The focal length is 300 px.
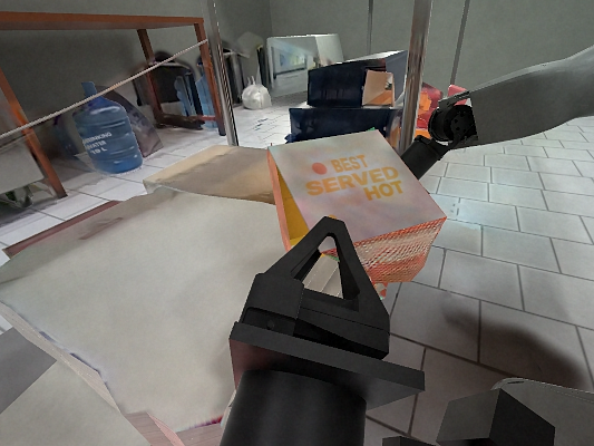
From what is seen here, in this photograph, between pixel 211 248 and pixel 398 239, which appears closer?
pixel 398 239

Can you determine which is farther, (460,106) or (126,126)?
(126,126)

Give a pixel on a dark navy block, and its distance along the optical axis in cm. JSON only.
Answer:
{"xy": [349, 75], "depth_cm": 94.3}

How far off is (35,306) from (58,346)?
8.3 cm

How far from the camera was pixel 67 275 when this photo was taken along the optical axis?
1.164 feet

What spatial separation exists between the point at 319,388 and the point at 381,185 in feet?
0.51

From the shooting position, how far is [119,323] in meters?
0.28

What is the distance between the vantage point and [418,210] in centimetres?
21.5

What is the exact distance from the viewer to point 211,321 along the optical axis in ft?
0.89

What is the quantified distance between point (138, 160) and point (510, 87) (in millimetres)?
1895

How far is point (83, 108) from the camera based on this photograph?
159.9 centimetres

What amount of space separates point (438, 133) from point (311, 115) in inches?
24.74

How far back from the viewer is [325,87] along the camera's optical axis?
1.01m

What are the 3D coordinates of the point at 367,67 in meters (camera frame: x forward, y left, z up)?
(0.922, -0.222, 0.486)

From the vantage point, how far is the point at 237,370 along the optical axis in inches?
5.16

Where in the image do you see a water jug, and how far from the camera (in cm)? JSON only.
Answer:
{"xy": [98, 114], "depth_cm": 160.2}

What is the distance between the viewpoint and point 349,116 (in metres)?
1.02

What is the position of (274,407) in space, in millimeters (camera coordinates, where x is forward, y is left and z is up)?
(108, 8, -66)

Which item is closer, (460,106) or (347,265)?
(347,265)
